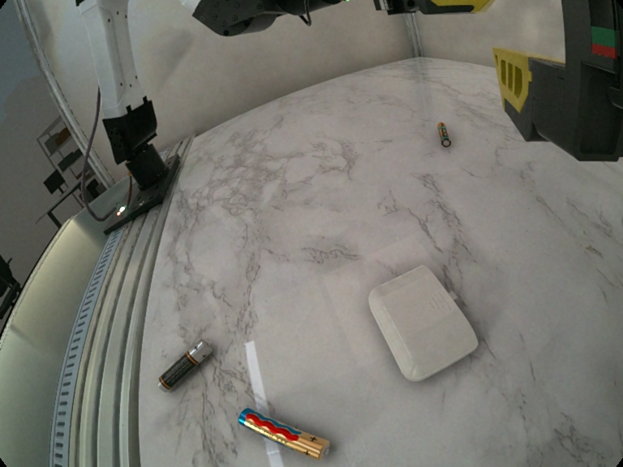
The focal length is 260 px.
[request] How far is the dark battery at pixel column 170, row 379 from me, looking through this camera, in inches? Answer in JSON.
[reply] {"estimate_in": 4.9}
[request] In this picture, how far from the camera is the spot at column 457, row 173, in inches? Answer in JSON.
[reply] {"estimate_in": 7.6}
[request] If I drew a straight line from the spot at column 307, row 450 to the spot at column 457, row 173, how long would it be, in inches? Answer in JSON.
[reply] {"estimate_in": 8.5}
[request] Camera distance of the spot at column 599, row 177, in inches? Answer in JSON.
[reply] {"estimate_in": 5.2}
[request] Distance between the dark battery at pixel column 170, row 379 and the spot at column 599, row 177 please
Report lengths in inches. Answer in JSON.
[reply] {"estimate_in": 14.6}
